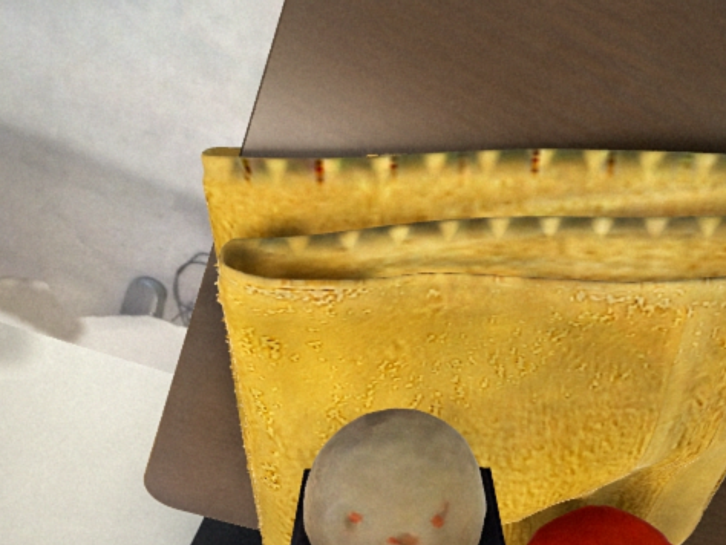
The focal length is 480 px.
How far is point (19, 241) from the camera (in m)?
0.88
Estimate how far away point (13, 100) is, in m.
0.75
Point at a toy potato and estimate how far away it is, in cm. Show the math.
Position in the image: (425, 484)
Edges: (306, 533), (480, 533)
Apparent size = 480 − 306 = 174 px
Physical size ≈ 3.2 cm
Depth = focal length × physical size ÷ apparent size = 480 × 3.2 ÷ 174 = 8.8 cm
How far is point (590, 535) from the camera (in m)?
0.16
